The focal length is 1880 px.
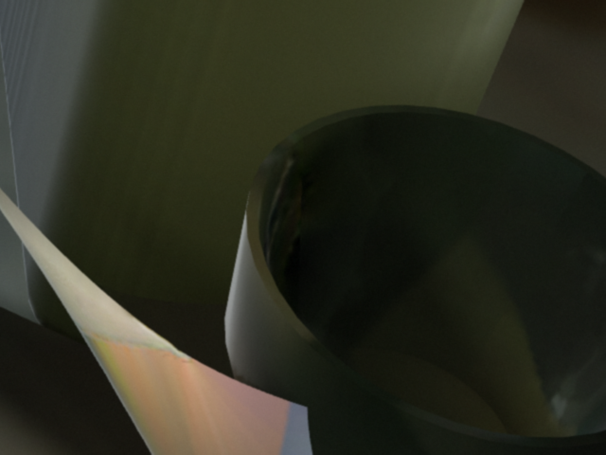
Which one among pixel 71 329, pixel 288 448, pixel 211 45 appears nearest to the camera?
pixel 288 448

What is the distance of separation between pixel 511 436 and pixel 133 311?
0.640 feet

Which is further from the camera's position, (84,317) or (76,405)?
(76,405)

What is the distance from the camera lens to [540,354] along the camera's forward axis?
70.5 cm

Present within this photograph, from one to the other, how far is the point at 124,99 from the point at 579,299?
0.18 metres

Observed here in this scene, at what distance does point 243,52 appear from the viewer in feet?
2.18

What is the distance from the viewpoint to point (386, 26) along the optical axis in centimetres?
66.9

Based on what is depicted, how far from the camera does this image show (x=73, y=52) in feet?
2.38

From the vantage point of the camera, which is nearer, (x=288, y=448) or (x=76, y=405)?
(x=288, y=448)

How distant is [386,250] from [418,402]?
0.06 metres

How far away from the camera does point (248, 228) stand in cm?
61.3

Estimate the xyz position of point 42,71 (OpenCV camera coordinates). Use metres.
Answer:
(-0.109, -0.065, 0.786)

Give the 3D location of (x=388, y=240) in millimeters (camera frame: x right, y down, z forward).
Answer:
(32, 5, 707)

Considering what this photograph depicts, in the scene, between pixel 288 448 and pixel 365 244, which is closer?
pixel 288 448

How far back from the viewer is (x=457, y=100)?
2.312 feet

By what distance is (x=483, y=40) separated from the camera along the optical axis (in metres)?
0.69

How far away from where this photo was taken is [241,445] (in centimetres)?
61.9

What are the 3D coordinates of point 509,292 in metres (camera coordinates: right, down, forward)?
(0.078, 0.025, 0.710)

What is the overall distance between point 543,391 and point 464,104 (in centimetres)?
11.2

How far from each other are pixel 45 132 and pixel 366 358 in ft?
0.54

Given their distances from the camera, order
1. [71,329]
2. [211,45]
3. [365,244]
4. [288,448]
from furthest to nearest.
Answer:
[71,329], [365,244], [211,45], [288,448]

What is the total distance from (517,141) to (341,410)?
154mm

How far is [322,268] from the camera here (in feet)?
2.29
